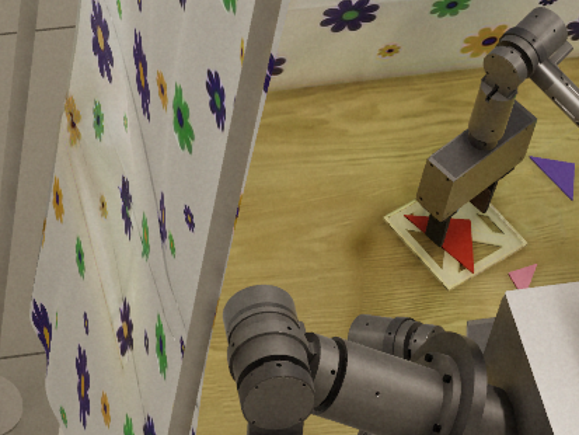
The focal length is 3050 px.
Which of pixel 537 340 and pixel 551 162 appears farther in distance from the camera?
pixel 551 162

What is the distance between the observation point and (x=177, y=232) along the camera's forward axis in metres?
3.193

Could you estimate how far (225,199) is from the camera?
9.171 feet

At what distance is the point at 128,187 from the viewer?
3539mm

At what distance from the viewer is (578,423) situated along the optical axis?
3011mm

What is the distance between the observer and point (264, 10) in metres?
2.578

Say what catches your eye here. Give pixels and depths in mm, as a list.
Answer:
- tangram board [452, 278]: 3736 mm
- purple medium triangle [567, 170]: 3859 mm

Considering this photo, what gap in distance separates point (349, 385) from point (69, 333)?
0.927 meters

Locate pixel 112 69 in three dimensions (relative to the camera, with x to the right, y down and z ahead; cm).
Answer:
(-20.3, -17.0, 351.0)

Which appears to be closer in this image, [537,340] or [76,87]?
[537,340]

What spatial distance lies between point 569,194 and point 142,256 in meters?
0.651

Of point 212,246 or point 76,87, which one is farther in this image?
point 76,87

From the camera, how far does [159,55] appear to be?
3194 mm

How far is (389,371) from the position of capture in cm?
304.9

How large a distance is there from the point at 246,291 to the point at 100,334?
0.689 m

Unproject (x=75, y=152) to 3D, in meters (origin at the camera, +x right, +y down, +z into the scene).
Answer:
(-0.264, -0.080, 3.746)

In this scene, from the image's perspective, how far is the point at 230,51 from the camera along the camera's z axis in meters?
2.900

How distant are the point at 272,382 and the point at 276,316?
9.2cm
